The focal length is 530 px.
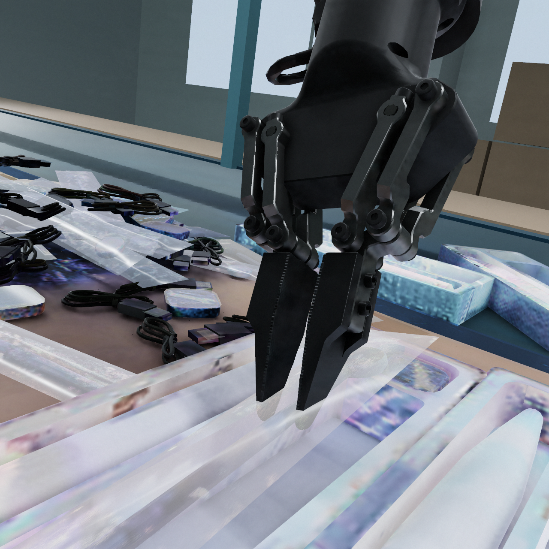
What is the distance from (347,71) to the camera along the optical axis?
20.4cm

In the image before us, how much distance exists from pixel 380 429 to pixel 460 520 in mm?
90

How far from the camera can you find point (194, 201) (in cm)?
87.8

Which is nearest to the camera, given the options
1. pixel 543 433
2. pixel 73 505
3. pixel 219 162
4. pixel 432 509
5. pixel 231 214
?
pixel 73 505

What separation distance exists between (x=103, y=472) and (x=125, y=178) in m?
0.900

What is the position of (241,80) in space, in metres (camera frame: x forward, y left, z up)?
(1.327, 0.083, 0.482)

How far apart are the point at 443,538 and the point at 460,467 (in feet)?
0.154

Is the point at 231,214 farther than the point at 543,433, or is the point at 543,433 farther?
the point at 231,214

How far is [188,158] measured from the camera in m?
1.471

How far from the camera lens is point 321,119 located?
0.211 meters

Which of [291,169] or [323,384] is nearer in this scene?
[323,384]

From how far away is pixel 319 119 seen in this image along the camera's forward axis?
211 mm

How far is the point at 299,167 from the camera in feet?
0.682

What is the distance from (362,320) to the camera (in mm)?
184

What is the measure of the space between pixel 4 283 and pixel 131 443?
0.248 meters

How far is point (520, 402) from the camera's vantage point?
0.280 m

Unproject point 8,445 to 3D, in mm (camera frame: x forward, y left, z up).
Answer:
(179, 89, -57)
